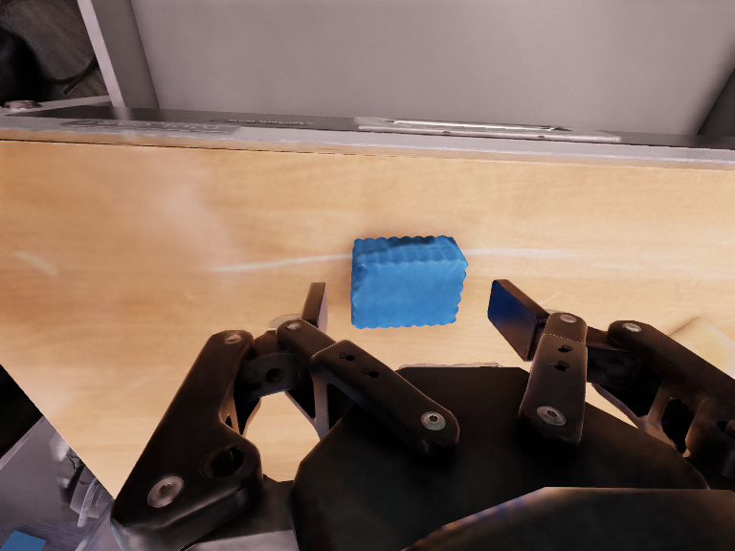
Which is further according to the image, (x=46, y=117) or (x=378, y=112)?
(x=378, y=112)

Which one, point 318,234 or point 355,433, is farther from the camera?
point 318,234

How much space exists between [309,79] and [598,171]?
0.902ft

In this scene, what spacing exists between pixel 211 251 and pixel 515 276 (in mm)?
194

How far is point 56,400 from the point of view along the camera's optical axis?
25.4cm

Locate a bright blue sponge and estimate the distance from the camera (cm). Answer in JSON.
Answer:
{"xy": [421, 273], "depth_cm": 17.1}

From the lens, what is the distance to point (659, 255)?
208mm

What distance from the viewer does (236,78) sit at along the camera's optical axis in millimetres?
317

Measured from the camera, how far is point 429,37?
307 millimetres

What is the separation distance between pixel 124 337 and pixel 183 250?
0.09 m

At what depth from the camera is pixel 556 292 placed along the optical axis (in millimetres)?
220

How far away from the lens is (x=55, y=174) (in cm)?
16.1

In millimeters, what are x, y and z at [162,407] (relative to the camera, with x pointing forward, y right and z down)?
(266, -172, 111)

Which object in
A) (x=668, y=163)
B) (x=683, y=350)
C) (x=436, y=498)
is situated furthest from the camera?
(x=668, y=163)

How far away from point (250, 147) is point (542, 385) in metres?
0.16

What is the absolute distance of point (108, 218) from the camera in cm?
17.5

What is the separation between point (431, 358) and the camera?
0.25m

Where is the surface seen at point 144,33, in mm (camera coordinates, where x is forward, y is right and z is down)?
(294, -207, -225)
